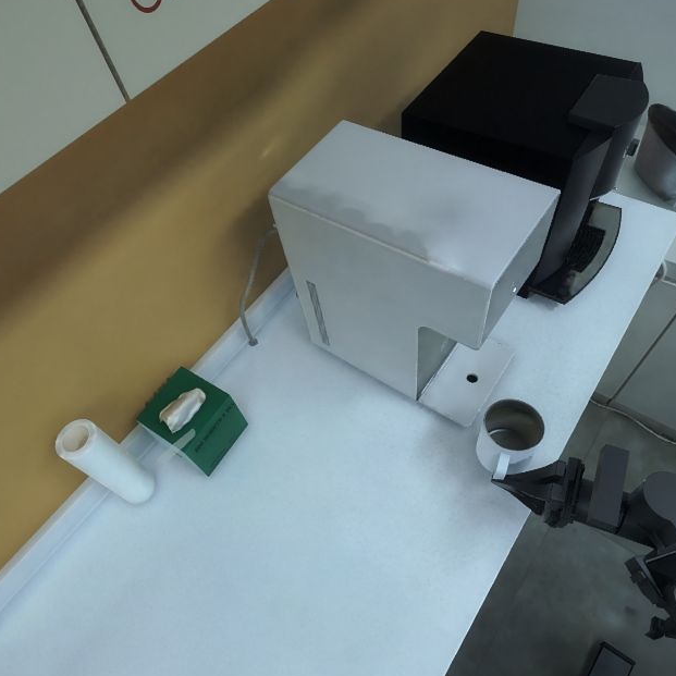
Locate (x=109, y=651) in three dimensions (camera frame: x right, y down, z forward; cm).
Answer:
(-34.1, 46.7, 73.1)

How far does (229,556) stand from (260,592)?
77 mm

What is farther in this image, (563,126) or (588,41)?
(588,41)

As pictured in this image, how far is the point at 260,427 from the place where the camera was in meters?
0.907

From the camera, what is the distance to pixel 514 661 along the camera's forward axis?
1363 mm

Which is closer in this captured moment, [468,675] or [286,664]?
[286,664]

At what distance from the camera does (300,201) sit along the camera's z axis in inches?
25.74

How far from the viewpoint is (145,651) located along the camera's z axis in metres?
0.725

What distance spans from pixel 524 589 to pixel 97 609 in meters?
1.197

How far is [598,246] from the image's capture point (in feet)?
3.291

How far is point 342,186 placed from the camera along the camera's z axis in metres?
0.659

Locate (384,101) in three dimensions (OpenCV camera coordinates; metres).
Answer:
(0.099, -0.502, 1.080)

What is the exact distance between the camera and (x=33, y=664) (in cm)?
73.2

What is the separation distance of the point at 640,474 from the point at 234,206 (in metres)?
1.524

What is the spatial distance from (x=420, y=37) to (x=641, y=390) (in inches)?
46.72

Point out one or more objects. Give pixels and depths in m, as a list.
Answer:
- white mug (511, 445): 0.779 m
- green tissue box (180, 415): 0.777 m
- white paper towel roll (121, 470): 0.761 m

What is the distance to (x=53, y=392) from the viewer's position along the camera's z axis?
2.319 ft

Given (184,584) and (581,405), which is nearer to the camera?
(184,584)
